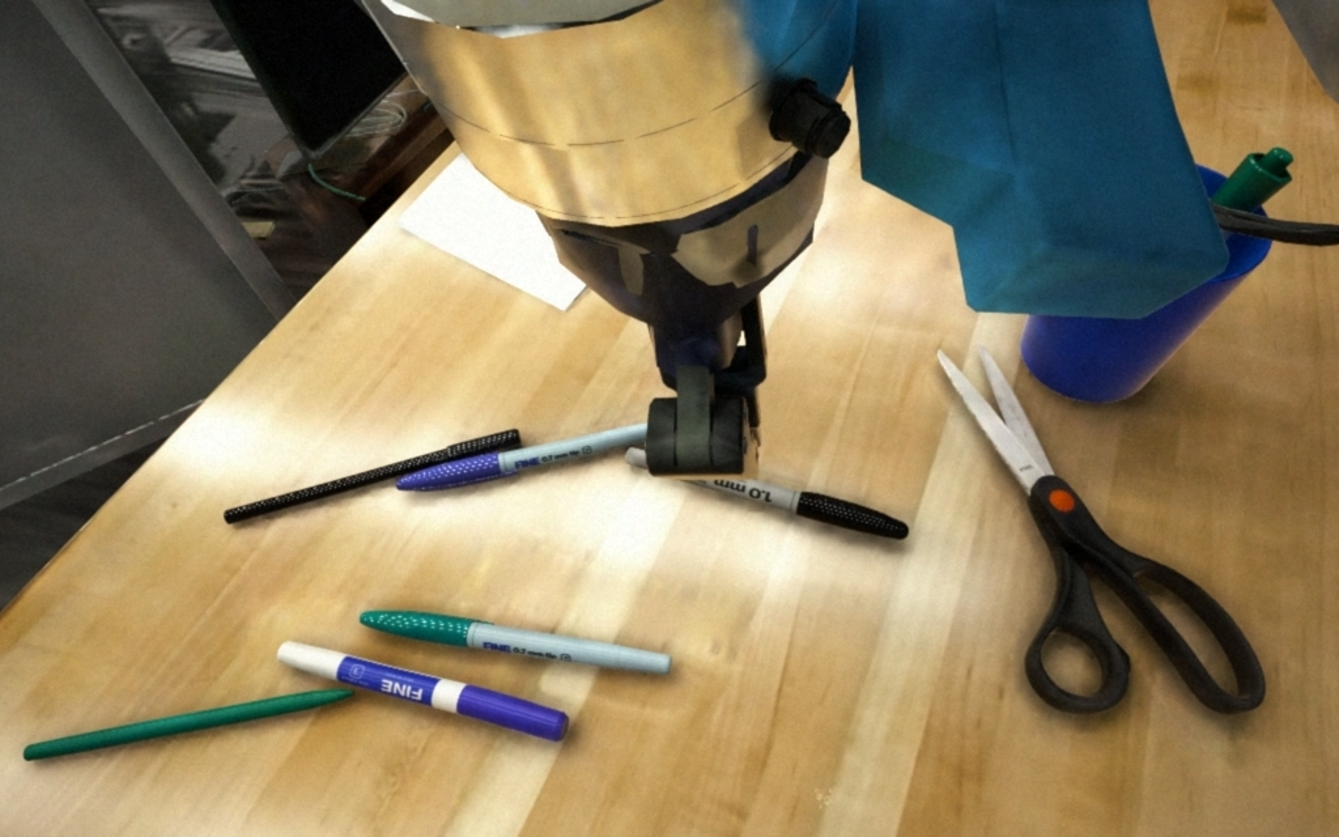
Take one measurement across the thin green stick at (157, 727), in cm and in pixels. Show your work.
Physical span ≈ 14.0 cm
Edges: (23, 753), (354, 691)
Apparent span = √((354 - 23)² + (753 - 691)²) = 337 px
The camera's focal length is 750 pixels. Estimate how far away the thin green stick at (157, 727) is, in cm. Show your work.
Distance from the camera = focal length × physical span / apparent span = 750 × 14.0 / 337 = 31.2 cm
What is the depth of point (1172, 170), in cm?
13.1
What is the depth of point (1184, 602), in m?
0.32
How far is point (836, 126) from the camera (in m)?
0.12
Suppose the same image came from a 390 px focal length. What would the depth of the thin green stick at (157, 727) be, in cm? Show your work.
Distance from the camera = focal length × physical span / apparent span = 390 × 14.0 / 337 = 16.2 cm
